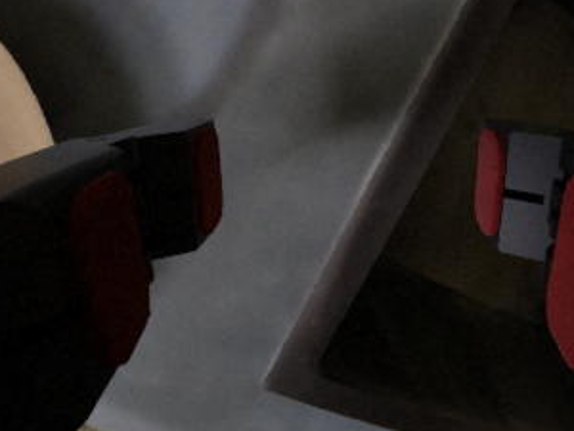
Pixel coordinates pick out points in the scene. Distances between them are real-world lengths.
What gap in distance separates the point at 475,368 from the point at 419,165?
216 millimetres

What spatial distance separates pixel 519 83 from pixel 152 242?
0.411 metres

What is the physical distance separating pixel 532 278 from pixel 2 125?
20.77 inches

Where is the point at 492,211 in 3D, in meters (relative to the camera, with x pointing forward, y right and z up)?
(0.125, 0.063, 0.002)

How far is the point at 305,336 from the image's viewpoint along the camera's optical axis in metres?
0.246

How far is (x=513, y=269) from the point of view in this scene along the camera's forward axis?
1.503 ft

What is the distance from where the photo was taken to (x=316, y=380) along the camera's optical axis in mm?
255

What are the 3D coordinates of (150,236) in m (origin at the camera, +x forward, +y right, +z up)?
(0.131, -0.042, -0.006)

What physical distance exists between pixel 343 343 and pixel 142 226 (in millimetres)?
212

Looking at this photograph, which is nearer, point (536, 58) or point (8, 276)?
point (8, 276)

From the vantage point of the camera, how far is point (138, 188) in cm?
11.5

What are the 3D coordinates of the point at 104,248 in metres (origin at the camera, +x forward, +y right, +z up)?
(0.073, -0.032, -0.005)

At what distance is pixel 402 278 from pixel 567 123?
0.827 feet

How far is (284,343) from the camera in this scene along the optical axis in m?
0.250

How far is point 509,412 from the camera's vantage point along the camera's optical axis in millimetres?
295

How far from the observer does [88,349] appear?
68mm

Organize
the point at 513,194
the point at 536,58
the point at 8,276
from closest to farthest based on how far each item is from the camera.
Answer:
the point at 8,276 → the point at 513,194 → the point at 536,58

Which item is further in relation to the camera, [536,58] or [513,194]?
[536,58]

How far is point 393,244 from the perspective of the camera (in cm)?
45.2

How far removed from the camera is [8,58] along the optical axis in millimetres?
168

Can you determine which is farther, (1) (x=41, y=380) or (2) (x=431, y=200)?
(2) (x=431, y=200)

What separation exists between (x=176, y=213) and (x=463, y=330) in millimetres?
344

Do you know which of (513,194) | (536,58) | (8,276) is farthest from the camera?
(536,58)
